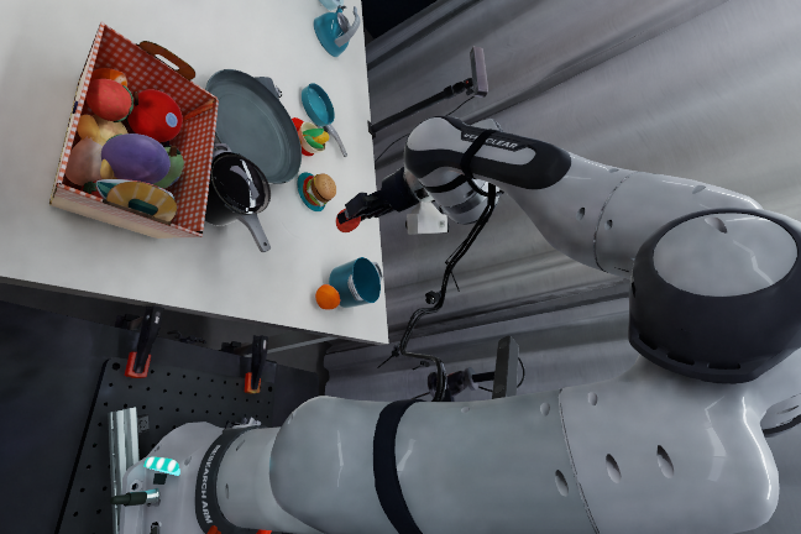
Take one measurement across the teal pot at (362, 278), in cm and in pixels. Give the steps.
True span ≈ 10.6 cm
Edges: (348, 262), (365, 303)
Span in pixels = √((365 - 348)² + (303 - 262)²) = 44 px
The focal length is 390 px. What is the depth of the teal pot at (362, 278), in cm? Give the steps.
Depth = focal length × true span / span in pixels = 390 × 10.6 / 44 = 94.0 cm
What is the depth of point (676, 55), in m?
1.336
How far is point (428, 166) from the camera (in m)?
0.542
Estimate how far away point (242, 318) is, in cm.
71.2
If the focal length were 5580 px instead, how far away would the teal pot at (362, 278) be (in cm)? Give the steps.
Depth = focal length × true span / span in pixels = 5580 × 10.6 / 44 = 1344.3 cm
